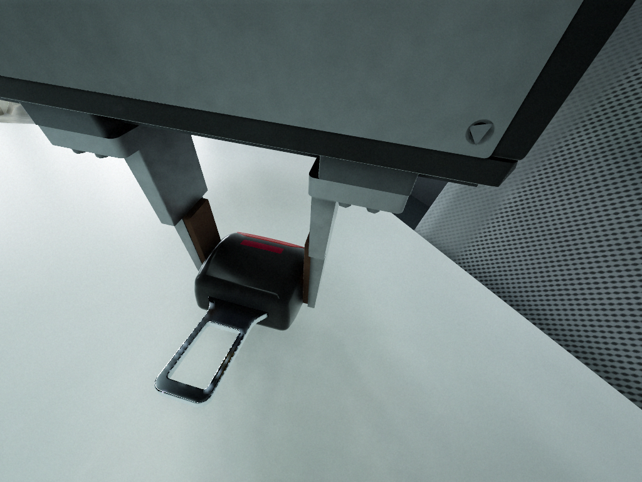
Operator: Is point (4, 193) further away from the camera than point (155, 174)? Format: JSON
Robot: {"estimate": true}
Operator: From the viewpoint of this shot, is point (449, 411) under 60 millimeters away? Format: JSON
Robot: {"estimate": false}
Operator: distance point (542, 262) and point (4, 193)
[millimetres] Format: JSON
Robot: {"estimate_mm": 522}
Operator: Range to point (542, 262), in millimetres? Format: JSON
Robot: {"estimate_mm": 217}
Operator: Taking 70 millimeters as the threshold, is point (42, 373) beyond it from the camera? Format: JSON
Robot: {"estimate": true}
